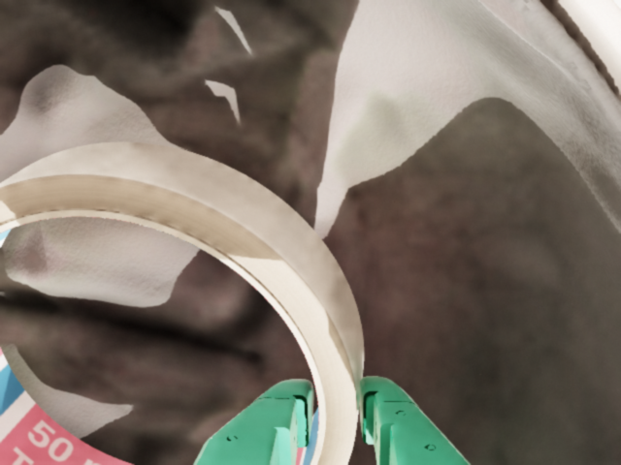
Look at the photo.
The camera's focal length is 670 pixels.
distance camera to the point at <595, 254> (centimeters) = 11.2
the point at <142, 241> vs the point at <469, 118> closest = point at <469, 118>
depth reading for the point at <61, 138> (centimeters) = 15.1
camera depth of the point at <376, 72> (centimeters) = 13.4
